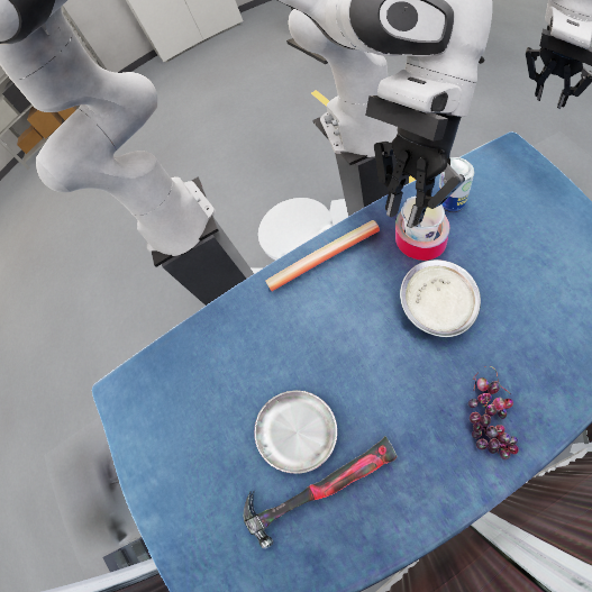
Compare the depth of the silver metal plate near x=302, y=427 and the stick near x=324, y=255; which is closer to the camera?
silver metal plate
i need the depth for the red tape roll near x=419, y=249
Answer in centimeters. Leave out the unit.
61.0
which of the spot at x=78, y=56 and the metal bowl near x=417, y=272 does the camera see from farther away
metal bowl near x=417, y=272
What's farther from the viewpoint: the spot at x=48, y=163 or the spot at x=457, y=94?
spot at x=48, y=163
